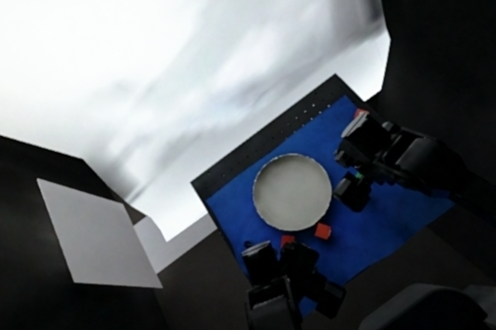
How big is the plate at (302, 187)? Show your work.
Physical span ≈ 19.8 cm
Edge pixels: (292, 153), (292, 231)
Span in the image = 231 − 153 = 78 px
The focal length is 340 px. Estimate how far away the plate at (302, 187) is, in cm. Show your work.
Depth = focal length × physical span / span in the image = 340 × 19.8 / 78 = 86.3 cm
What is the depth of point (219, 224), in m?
0.92
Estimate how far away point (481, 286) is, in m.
1.22
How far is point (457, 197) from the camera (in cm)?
46.1
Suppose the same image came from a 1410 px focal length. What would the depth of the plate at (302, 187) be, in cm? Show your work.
Depth = focal length × physical span / span in the image = 1410 × 19.8 / 78 = 357.9 cm
